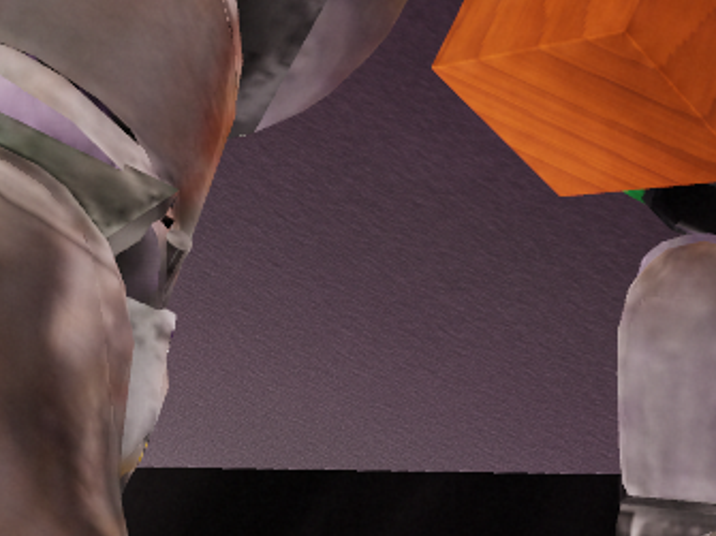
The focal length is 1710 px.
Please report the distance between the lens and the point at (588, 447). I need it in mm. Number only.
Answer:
450
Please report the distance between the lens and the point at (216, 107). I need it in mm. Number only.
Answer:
90
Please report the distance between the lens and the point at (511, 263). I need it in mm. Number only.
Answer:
375
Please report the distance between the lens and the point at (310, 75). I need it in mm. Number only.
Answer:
112
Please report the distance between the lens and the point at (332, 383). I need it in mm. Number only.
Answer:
490
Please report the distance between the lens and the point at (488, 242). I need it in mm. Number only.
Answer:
371
